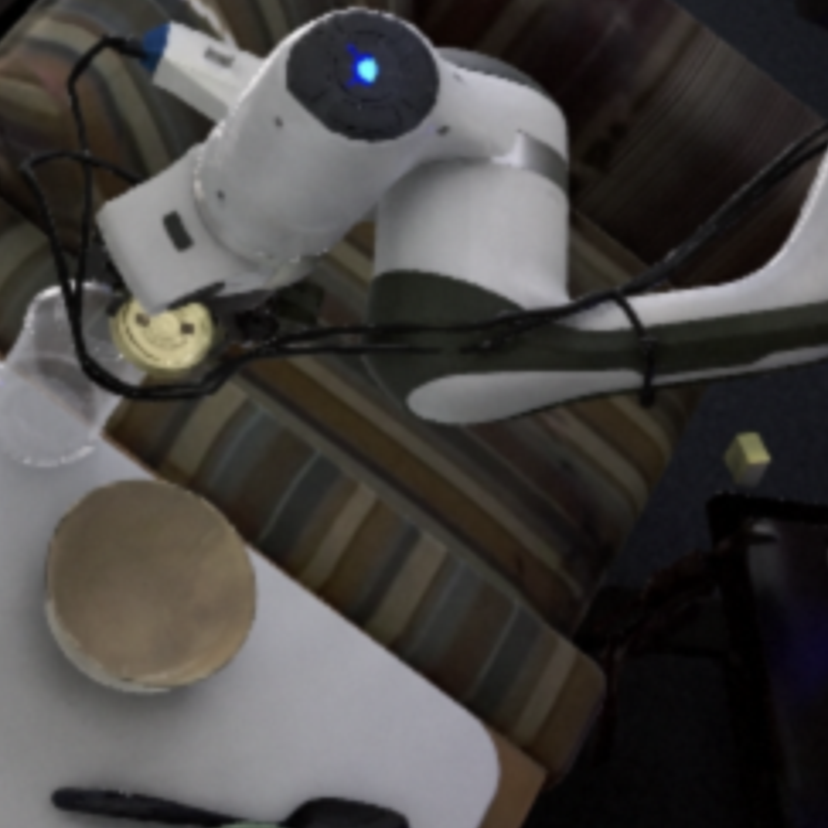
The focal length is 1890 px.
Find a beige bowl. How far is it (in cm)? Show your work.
Position in the image: (117, 567)
Edges: (44, 586), (254, 586)
Span in the image = 254 - 44 = 210 px
Real span: about 14.4 cm
Depth = focal length * real span / span in the image = 1890 * 14.4 / 210 = 129.6 cm
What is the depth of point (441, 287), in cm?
89.3
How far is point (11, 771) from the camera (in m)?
1.249
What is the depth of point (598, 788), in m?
2.207
